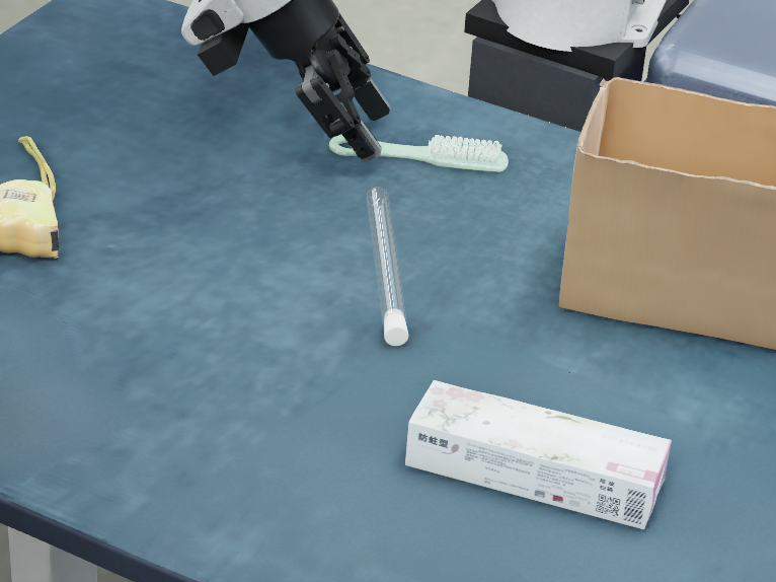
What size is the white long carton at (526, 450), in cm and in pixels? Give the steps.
Real span ≈ 19.5 cm
Opposite edges: (409, 421), (661, 485)
Apparent span = √((661 - 409)² + (485 - 421)²) = 260 px
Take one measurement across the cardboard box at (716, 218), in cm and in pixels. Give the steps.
Real span ≈ 20.2 cm
Opposite edges: (695, 333), (739, 101)
Apparent span = √((739 - 695)² + (333 - 101)²) = 236 px
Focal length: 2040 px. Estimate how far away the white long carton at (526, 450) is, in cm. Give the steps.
Distance = focal length · real span / apparent span = 2040 · 19.5 / 260 = 153.0 cm
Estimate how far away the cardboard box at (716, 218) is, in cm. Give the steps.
Distance = focal length · real span / apparent span = 2040 · 20.2 / 236 = 174.6 cm
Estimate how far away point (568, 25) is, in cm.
206.8
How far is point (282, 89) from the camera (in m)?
1.995
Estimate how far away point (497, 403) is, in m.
1.562
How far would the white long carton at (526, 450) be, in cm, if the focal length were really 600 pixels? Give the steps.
Distance = focal length · real span / apparent span = 600 · 19.5 / 260 = 45.0 cm
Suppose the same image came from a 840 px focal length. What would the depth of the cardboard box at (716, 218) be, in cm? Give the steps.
Distance = focal length · real span / apparent span = 840 · 20.2 / 236 = 71.9 cm
